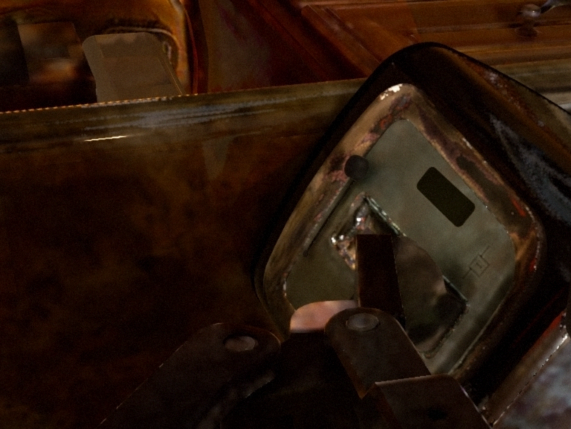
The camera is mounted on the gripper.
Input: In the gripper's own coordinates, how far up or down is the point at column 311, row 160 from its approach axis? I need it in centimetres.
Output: In gripper coordinates, the vertical correction needed to align with the point at column 311, row 160 is 4.9 centimeters down.
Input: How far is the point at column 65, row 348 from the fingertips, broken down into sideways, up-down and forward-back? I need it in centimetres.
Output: Shift 17.3 centimeters to the left, 15.0 centimeters down and 22.4 centimeters forward.
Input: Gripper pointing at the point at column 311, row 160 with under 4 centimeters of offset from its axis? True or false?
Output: False
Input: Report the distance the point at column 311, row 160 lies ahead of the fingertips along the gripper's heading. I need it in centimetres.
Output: Roughly 24.0 centimeters.
